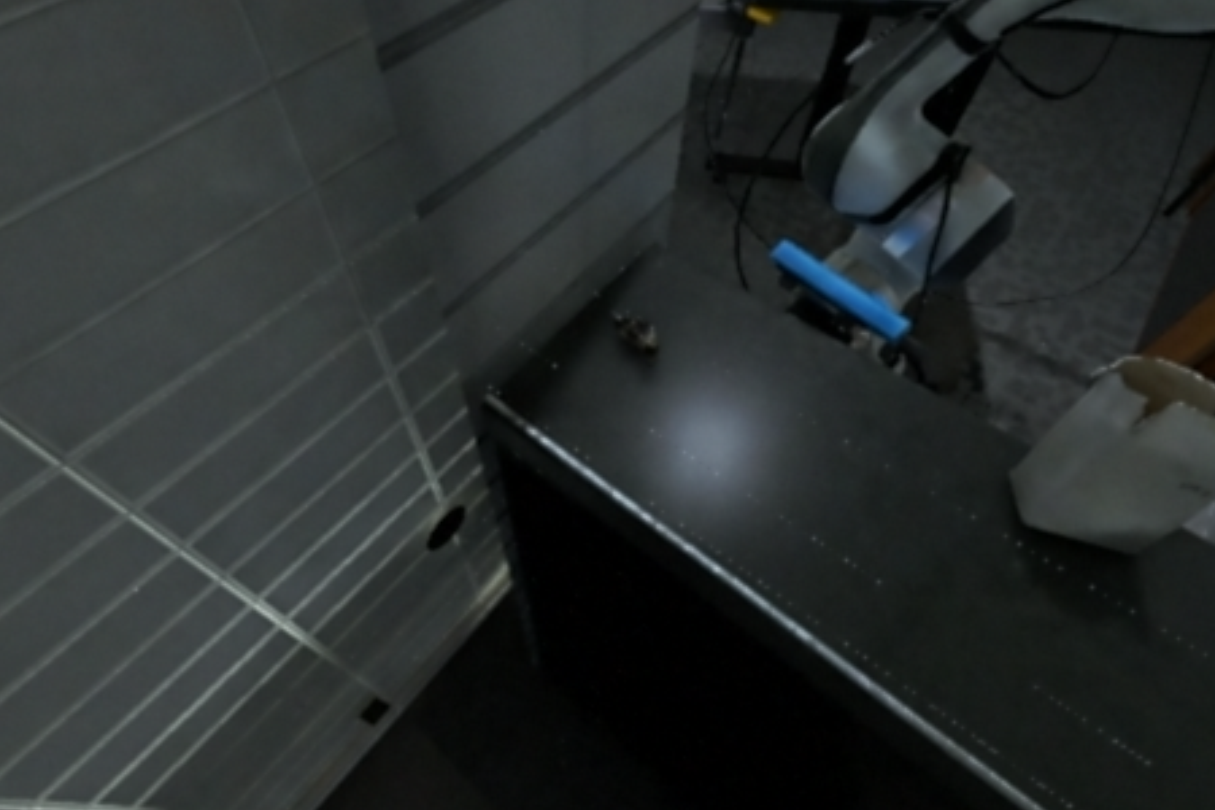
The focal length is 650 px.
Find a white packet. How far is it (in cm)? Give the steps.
Pixel: (1165, 438)
Endpoints: (1102, 367), (1182, 525)
Size in pixels = √((1182 - 1102)² + (525 - 367)²) = 177 px
True size ≈ 9.8 cm
Distance from the camera = focal length · true size / size in pixels = 650 · 9.8 / 177 = 36.0 cm
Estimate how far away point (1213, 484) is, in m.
0.332
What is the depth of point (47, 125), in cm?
30.9
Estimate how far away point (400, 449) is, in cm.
71.3
